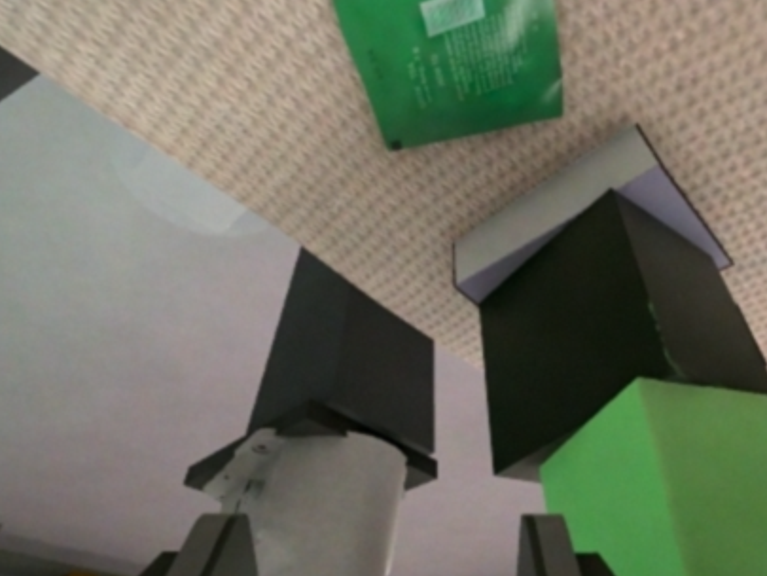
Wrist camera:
- Seen from my wrist camera, is the green packet at (419, 29) above or below my line, and how far? (Unit: cm) Number only. Positive means down.
= -9.3
- Before grasping the shallow rectangular box at (493, 247), does the gripper need to go left?
= no
- Tell me how much farther the gripper must advance to line up with the shallow rectangular box at (493, 247). (Unit: cm) Number only.
= 20.6
- What's the fingertip-to-target distance if the target is the surface at (500, 234)? (Unit: cm) Number only.
= 21.6
- In the wrist-mounted camera's picture, how far above or below the tool's aim does the surface at (635, 224) appear? (Unit: cm) Number only. Positive means down.
= -0.8
